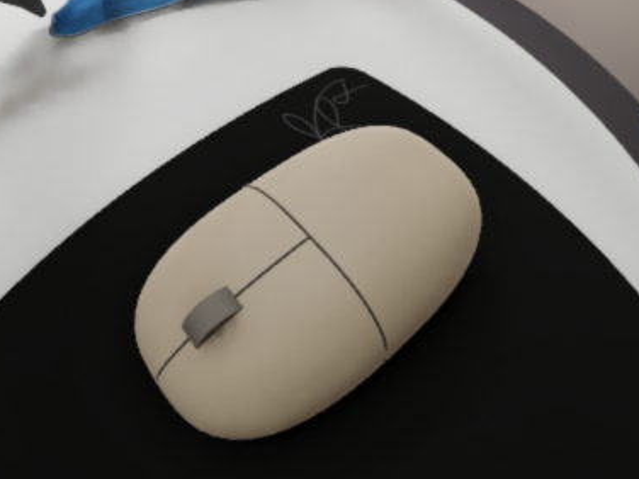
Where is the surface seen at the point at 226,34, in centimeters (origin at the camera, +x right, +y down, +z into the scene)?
(-5.4, -12.3, 17.7)

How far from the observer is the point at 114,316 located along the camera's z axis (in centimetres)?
8.8

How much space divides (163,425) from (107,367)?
0.024 meters

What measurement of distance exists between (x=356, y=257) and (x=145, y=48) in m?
0.191

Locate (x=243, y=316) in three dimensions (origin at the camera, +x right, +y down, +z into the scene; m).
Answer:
(-0.015, 0.015, 0.066)

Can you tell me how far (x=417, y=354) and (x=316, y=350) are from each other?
4.0cm

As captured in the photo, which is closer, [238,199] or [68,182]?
[238,199]

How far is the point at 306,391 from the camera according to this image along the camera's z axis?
2.56 inches

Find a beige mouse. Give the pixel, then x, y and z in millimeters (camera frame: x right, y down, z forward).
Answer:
(271,362), at (-9, 24, 63)

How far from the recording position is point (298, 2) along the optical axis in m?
0.208

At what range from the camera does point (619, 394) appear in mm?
85

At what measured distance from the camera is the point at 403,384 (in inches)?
3.40

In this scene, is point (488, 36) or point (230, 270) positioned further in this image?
point (488, 36)

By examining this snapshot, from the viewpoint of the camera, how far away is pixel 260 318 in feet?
0.215

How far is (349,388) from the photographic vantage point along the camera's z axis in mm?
72

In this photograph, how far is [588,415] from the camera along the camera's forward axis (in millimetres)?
82

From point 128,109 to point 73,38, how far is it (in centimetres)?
13.9

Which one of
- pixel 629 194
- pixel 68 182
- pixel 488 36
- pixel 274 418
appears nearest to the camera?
pixel 274 418
